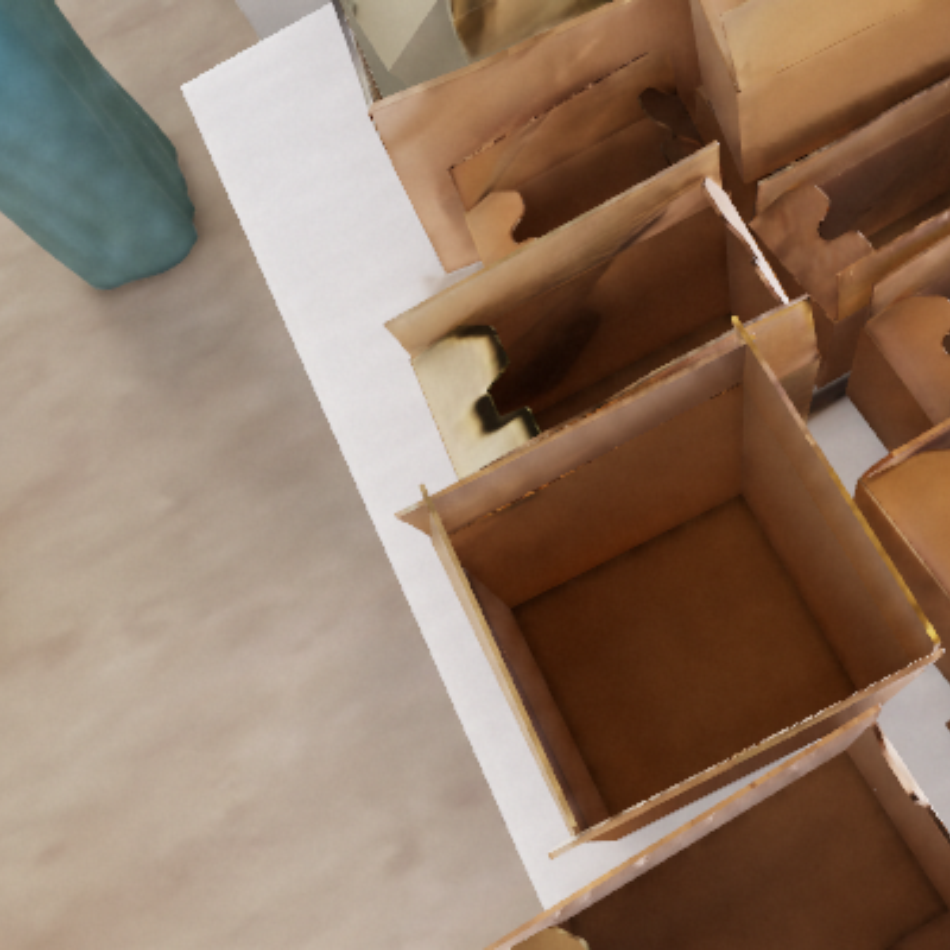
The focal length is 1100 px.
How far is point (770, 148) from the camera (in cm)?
71.4
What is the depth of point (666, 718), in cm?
76.7
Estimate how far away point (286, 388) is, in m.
1.62
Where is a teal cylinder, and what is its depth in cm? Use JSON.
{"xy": [67, 134], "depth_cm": 142.0}
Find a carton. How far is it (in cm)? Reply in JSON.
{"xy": [659, 630], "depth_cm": 78.6}
